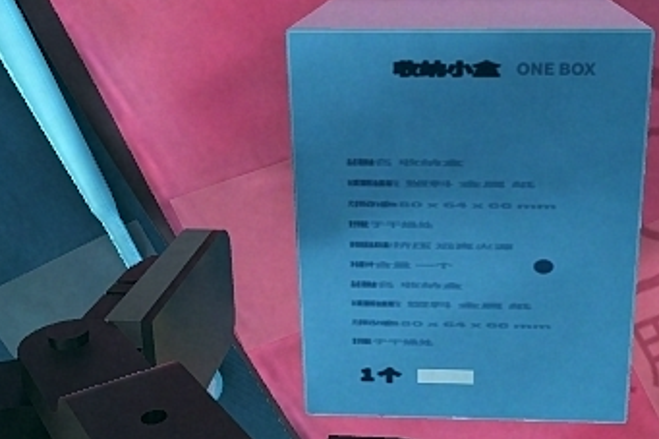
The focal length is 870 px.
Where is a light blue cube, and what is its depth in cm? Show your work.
Pixel: (478, 234)
Edges: (293, 207), (641, 207)
Size in the image = 641 - 293 = 348 px
Physical size ≈ 7.0 cm
Distance = focal length * physical size / size in the image = 870 * 7.0 / 348 = 17.5 cm
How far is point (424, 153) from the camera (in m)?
0.173
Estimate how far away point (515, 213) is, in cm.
17.6
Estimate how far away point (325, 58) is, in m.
0.169
